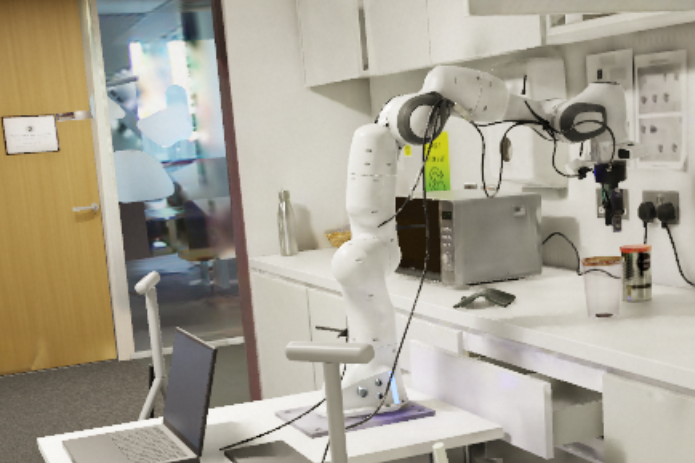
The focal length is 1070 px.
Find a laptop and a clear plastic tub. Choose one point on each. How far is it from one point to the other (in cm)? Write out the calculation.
Laptop: pixel (133, 447), depth ≈ 227.2 cm
Clear plastic tub: pixel (601, 289), depth ≈ 242.5 cm
Difference in the image plane ≈ 108.3 cm
Depth difference = 242.5 - 227.2 = 15.3 cm
Total distance = sqrt(difference in the image plane^2 + depth difference^2) = sqrt(108.3^2 + 15.3^2) = 109.4 cm
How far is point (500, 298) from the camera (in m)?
2.736
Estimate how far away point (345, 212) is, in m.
4.354
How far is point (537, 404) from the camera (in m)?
2.174
